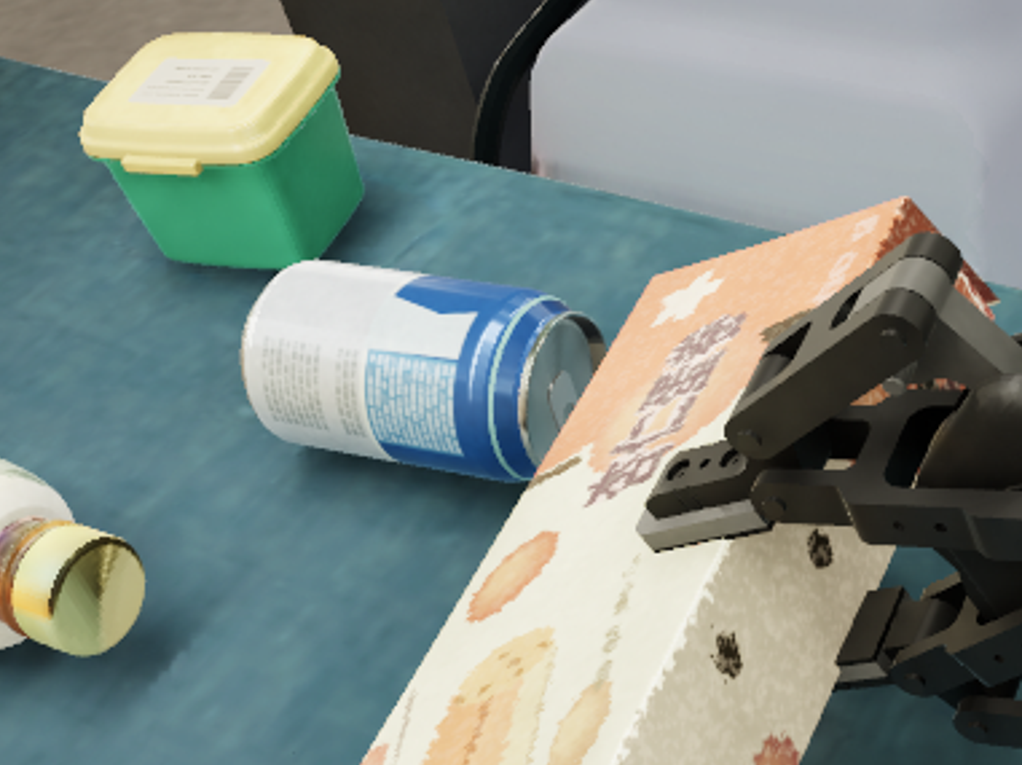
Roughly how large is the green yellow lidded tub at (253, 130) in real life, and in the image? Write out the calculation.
Physical span ≈ 10.2 cm
Edges: (83, 150), (353, 150)
Span in pixels = 353 - 83 = 270 px
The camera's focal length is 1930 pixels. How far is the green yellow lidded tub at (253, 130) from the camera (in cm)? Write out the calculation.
Depth = focal length * physical span / span in pixels = 1930 * 10.2 / 270 = 72.9 cm
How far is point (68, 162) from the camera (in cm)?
86.2
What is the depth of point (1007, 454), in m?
0.37
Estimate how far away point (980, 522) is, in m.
0.37
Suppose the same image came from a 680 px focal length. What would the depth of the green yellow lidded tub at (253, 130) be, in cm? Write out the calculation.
Depth = focal length * physical span / span in pixels = 680 * 10.2 / 270 = 25.7 cm
